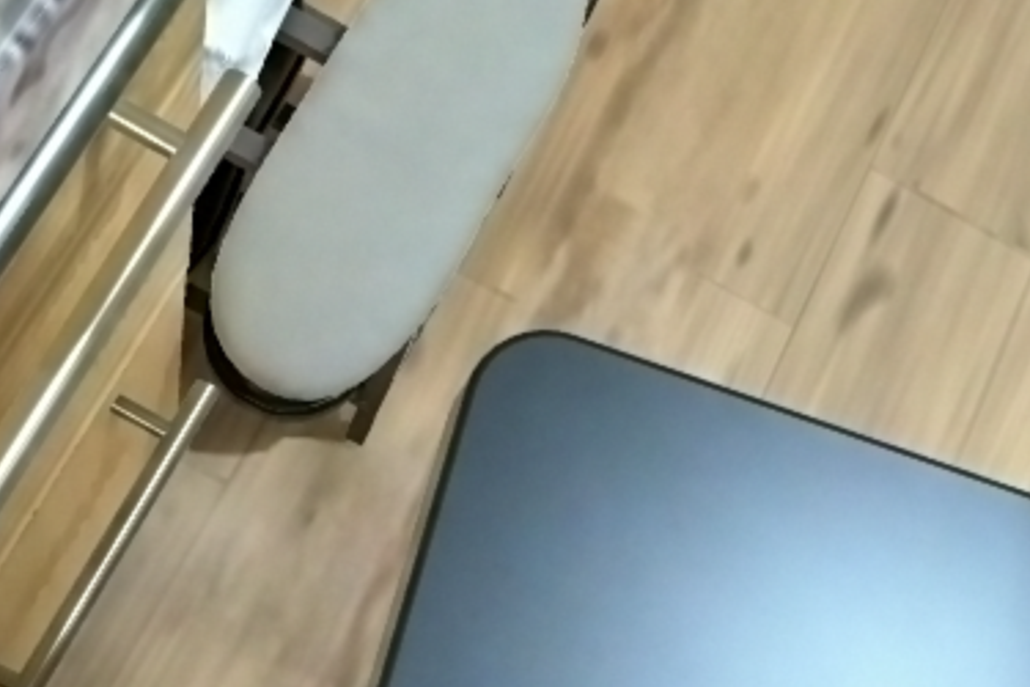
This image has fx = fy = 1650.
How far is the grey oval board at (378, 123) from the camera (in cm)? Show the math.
Actual span ≈ 10.4 cm
Edges: (313, 84), (498, 195)
Span in pixels = √((498 − 313)² + (195 − 84)²) = 216 px
Distance = focal length × actual span ÷ span in pixels = 1650 × 10.4 ÷ 216 = 79.4 cm
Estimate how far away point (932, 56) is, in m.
1.31
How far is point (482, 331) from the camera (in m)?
1.17
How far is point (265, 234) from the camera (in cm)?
77.2
